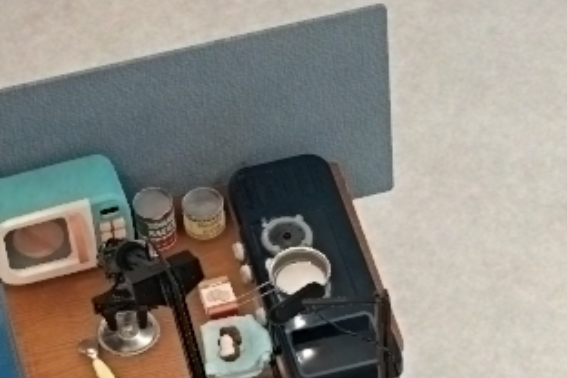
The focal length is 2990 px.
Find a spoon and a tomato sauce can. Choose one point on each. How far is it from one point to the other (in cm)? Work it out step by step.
Spoon: at (106, 375), depth ≈ 465.1 cm
Tomato sauce can: at (164, 235), depth ≈ 480.5 cm
Gap in the image plane ≈ 24.0 cm
Depth gap = 480.5 - 465.1 = 15.4 cm
Total distance = √(gap in the image plane² + depth gap²) = √(24.0² + 15.4²) = 28.5 cm
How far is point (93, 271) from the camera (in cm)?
480.3
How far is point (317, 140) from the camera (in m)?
4.915
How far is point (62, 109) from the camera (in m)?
4.684
